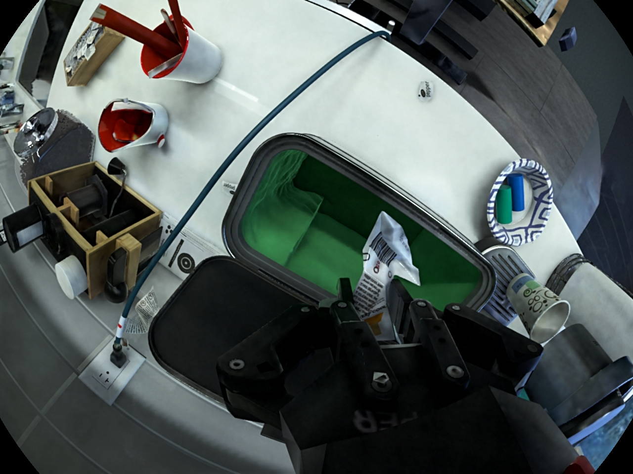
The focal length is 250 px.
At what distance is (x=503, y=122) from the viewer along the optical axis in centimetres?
97.9

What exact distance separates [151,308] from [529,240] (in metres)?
0.67

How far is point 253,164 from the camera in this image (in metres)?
0.18

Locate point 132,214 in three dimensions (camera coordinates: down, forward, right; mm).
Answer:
(-47, 425, -382)

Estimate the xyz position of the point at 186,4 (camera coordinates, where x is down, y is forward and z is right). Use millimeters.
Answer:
(-438, 280, -244)

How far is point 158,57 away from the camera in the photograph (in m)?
0.26

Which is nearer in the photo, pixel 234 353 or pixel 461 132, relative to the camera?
pixel 234 353

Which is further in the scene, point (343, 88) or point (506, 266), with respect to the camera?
point (506, 266)

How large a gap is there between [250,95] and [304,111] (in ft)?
0.30

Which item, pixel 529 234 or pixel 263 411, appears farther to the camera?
pixel 529 234

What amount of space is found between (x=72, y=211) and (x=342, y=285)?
475 mm

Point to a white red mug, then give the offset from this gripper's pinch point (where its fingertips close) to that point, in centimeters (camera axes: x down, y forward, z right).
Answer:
(203, 59), offset (-29.6, 10.9, -19.8)

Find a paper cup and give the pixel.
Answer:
(530, 293)

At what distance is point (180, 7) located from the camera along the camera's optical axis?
28.2 centimetres

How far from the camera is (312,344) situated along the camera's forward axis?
0.11 metres

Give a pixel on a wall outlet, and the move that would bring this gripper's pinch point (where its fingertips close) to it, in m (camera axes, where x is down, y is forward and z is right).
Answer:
(93,376), offset (0.177, 0.066, -0.376)

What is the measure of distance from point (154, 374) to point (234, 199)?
358mm

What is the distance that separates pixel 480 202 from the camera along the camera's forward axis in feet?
1.19

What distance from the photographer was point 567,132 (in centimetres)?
89.1

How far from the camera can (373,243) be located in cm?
15.0

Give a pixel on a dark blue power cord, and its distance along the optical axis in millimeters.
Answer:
(346, 52), 269 millimeters

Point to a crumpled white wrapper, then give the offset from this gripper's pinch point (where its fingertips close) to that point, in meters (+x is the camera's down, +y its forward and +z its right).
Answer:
(389, 243), offset (-0.034, -0.013, 0.012)
